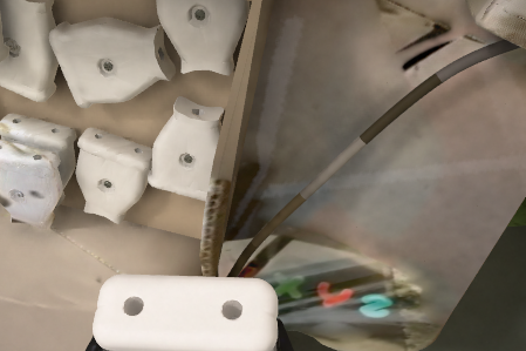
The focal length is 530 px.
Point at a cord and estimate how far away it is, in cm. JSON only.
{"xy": [259, 238], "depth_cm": 24.9}
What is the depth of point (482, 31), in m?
0.201
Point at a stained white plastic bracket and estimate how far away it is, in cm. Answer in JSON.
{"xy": [38, 193], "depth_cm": 25.1}
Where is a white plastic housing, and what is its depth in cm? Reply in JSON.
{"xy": [163, 310], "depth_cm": 10.4}
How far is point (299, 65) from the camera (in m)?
0.224
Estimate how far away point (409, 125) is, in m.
0.231
